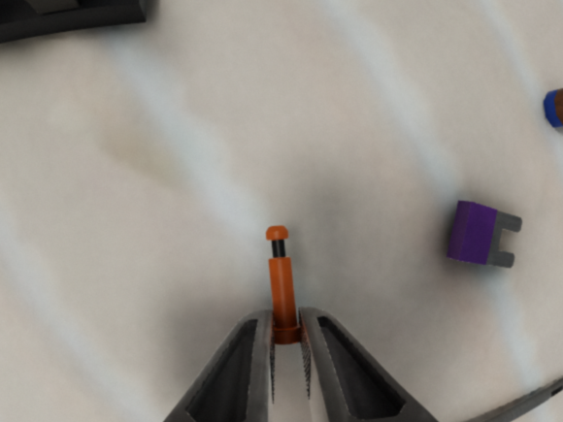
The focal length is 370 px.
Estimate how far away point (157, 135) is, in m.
0.120
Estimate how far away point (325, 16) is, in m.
0.129
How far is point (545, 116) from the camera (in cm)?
15.0
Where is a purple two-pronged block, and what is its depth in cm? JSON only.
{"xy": [488, 221], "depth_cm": 13.3}
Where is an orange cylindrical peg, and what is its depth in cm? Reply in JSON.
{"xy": [286, 313], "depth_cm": 9.0}
